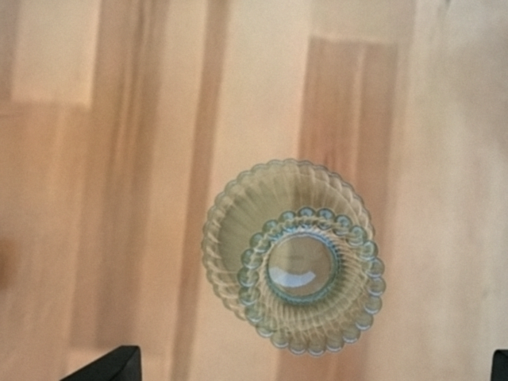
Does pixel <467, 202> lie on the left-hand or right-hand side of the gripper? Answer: right
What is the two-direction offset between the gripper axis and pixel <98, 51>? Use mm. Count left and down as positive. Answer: [+78, -65]
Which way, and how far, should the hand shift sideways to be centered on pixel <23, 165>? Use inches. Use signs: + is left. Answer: +4.3
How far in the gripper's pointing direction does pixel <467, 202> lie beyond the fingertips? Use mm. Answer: 127
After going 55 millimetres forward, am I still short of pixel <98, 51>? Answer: yes
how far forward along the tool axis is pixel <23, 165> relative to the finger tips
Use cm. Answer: 12.5
